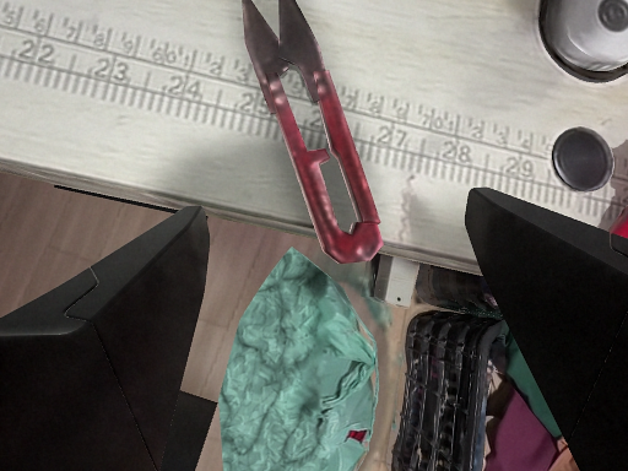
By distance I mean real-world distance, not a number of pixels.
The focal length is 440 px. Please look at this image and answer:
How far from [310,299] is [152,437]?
0.51m

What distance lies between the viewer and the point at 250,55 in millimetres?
155

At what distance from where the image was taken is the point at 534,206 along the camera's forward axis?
9.1 centimetres

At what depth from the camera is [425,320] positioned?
0.88 metres

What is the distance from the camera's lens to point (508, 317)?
94 millimetres

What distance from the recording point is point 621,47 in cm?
16.8

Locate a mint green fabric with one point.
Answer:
[315, 418]

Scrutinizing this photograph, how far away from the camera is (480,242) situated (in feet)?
0.34

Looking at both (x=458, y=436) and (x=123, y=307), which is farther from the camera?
(x=458, y=436)

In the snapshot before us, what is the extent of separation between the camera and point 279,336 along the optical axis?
572 millimetres

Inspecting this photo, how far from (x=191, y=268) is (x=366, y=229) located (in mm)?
72

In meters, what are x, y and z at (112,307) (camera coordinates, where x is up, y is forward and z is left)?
(-0.010, 0.064, 0.029)

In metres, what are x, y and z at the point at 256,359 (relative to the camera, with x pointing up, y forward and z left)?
(-0.159, 0.562, 0.073)

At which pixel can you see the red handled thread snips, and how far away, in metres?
(266, 57), 0.156 metres

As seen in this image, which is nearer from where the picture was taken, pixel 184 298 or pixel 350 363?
pixel 184 298

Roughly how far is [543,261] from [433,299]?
2.883 feet

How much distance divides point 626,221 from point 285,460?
56.9 centimetres

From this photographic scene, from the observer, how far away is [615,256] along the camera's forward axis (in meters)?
0.07
